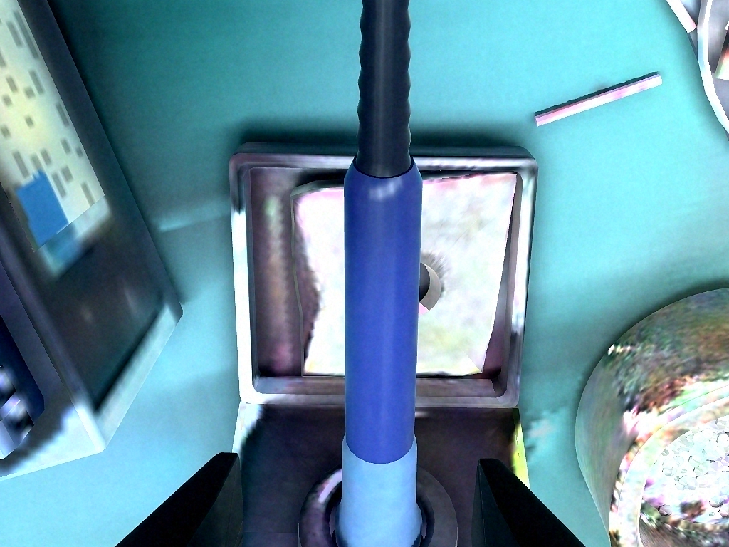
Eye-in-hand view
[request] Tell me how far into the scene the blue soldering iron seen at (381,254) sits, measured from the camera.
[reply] about 15.1 centimeters
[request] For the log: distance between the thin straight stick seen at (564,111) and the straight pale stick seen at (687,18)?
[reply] about 4.0 centimeters
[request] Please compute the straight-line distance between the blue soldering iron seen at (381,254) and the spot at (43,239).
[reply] about 8.2 centimeters
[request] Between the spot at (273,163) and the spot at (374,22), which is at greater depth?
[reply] the spot at (273,163)
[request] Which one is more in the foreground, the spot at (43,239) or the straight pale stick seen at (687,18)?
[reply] the spot at (43,239)
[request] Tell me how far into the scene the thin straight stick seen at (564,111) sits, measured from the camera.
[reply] about 23.5 centimeters
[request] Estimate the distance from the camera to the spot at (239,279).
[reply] about 23.9 centimeters
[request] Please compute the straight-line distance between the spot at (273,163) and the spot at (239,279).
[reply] about 3.6 centimeters
